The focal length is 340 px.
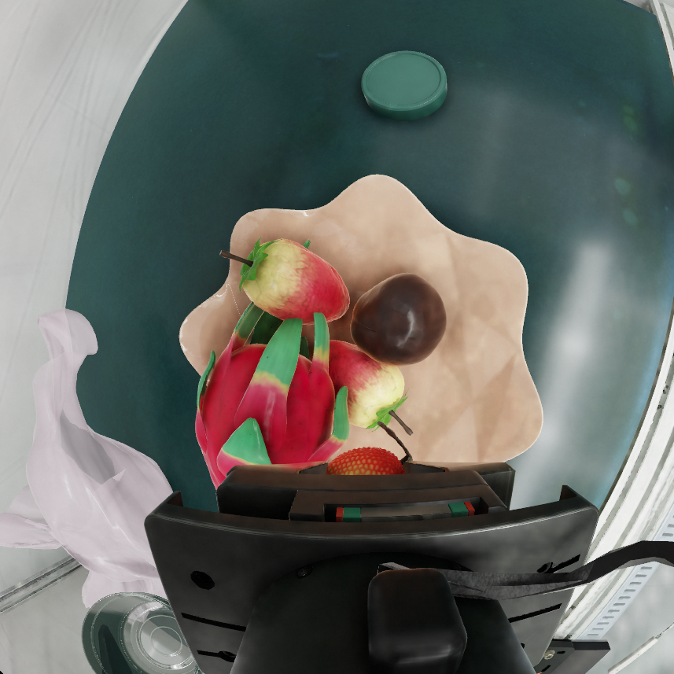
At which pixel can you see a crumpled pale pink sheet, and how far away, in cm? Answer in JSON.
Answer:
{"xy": [82, 492], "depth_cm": 21.8}

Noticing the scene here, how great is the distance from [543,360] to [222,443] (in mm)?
231

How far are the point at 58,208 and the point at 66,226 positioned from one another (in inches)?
1.29

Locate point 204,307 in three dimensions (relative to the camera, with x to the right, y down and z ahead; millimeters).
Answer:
(-101, -22, 244)

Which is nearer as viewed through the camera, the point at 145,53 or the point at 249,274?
the point at 249,274

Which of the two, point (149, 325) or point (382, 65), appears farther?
point (149, 325)

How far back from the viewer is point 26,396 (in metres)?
0.383

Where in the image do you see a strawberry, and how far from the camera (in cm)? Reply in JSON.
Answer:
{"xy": [301, 289], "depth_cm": 19.9}

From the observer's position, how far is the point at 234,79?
0.987 feet

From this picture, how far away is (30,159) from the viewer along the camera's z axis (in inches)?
11.19

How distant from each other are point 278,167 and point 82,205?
14.74 inches

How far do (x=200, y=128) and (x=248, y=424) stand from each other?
0.340 metres

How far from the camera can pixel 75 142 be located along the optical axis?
13.45 inches

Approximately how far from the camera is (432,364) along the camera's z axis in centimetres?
24.2

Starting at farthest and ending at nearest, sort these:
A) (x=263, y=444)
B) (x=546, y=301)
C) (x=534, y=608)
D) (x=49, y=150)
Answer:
(x=49, y=150) > (x=546, y=301) > (x=263, y=444) > (x=534, y=608)

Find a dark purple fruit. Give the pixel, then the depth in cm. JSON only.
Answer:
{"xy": [411, 311], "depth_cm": 18.3}

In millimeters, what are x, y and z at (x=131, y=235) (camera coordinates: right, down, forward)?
(-253, -123, 350)

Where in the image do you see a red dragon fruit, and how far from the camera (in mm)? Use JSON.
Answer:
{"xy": [279, 402], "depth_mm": 180}

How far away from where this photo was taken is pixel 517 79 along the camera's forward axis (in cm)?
21.2

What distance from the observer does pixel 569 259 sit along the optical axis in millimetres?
213

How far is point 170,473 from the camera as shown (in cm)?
34.5
